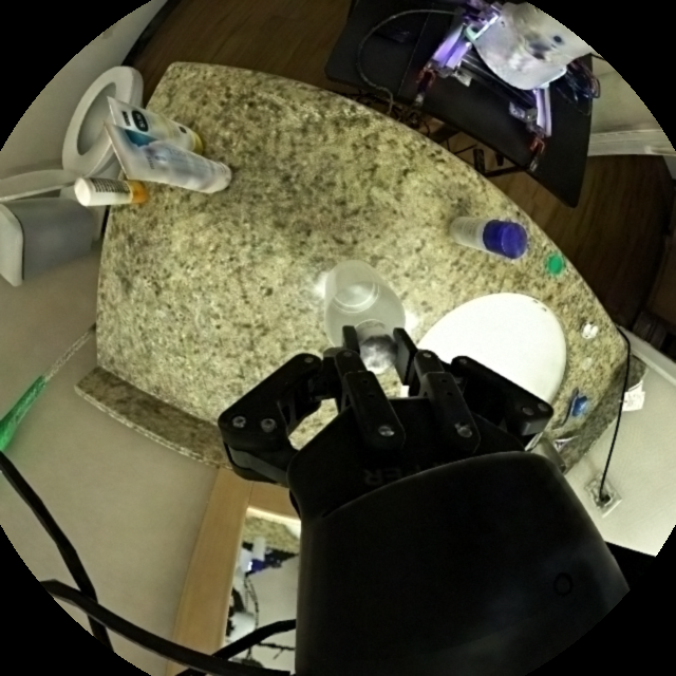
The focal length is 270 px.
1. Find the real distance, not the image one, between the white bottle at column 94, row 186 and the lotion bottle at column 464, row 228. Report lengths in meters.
0.424
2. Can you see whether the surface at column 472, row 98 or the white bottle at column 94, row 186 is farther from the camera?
surface at column 472, row 98
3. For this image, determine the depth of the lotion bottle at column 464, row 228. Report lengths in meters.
0.268
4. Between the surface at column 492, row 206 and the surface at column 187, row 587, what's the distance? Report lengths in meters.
0.627
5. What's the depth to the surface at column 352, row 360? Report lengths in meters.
0.120
